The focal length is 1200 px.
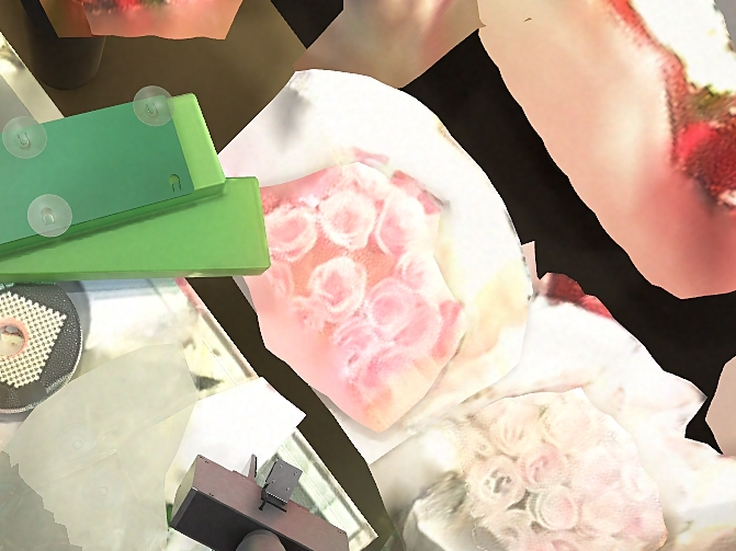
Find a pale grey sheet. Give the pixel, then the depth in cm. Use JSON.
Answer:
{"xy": [92, 547], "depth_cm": 118.7}

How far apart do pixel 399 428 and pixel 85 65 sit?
2.788 feet

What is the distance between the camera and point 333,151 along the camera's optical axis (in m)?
1.50

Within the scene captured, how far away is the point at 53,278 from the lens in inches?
48.80

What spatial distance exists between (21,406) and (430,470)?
53.4 cm

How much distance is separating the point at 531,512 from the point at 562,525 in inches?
1.59

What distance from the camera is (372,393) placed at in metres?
1.46

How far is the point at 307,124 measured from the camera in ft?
4.87

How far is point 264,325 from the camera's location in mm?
1437

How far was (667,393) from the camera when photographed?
1547 millimetres

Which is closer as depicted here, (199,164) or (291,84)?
(199,164)

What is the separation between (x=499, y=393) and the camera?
60.47 inches

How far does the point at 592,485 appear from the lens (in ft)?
4.90

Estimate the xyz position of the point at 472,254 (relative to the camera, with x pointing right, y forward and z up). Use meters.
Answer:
(0.129, 1.500, 0.026)

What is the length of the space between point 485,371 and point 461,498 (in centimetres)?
16.4

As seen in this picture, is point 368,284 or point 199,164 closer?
point 199,164

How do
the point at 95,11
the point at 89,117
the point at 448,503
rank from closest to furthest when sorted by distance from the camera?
the point at 89,117 < the point at 95,11 < the point at 448,503

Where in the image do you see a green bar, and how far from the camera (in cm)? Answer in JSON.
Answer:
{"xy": [123, 250], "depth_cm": 124.6}

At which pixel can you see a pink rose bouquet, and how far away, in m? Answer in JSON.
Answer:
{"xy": [346, 286], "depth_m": 1.467}

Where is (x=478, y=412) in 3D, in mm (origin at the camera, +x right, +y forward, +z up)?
(141, 1544, -175)
